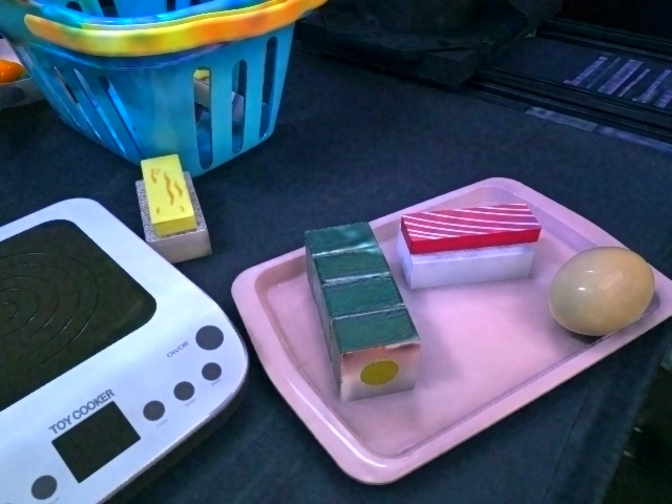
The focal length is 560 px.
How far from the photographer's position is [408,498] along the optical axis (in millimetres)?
233

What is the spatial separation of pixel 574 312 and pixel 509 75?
1.027 feet

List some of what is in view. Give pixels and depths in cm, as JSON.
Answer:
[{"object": "egg", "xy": [612, 298], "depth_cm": 26.8}, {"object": "yellow block", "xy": [170, 181], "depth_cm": 35.8}, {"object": "white block", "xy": [507, 260], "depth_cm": 31.7}, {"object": "green sliced block", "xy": [328, 275], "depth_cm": 27.8}]

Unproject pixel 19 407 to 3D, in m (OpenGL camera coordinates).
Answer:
(-0.130, -0.064, -0.229)

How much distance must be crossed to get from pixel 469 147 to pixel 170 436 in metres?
0.33

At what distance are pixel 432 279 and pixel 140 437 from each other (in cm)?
17.4

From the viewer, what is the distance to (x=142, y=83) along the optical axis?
1.111 feet

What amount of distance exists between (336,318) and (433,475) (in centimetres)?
7.9

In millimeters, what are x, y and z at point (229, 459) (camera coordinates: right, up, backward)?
(-47, -92, -247)

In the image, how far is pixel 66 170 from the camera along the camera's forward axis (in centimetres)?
43.1

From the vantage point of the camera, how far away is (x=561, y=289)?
279 mm

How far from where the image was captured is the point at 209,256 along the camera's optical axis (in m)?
0.35

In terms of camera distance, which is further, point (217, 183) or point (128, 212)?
point (217, 183)

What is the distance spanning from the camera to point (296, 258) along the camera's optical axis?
0.33 meters

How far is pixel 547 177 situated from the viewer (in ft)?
1.37

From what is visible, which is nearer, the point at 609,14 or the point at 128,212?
the point at 128,212

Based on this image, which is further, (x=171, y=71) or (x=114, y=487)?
(x=171, y=71)

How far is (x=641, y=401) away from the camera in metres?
0.27
